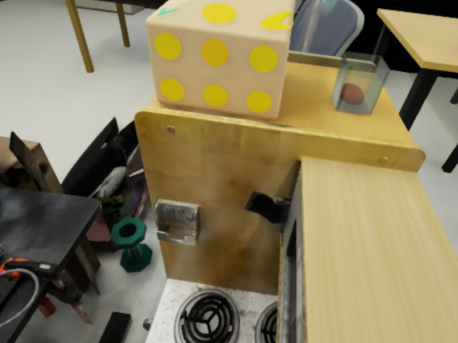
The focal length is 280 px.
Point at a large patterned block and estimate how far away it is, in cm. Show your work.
Position in the image: (225, 20)
Edges: (145, 21), (289, 41)
Apparent size = sqrt((289 - 145)**2 + (41 - 21)**2) = 145 px
Real size ~ 17.6 cm
Depth = focal length * real size / apparent size = 280 * 17.6 / 145 = 34.0 cm
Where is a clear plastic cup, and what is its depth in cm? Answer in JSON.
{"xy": [357, 78], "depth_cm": 40.0}
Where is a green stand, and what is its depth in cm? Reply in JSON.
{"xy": [130, 261], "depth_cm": 120.6}
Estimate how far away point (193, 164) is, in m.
0.41
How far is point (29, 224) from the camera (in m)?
0.57
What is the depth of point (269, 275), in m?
0.58
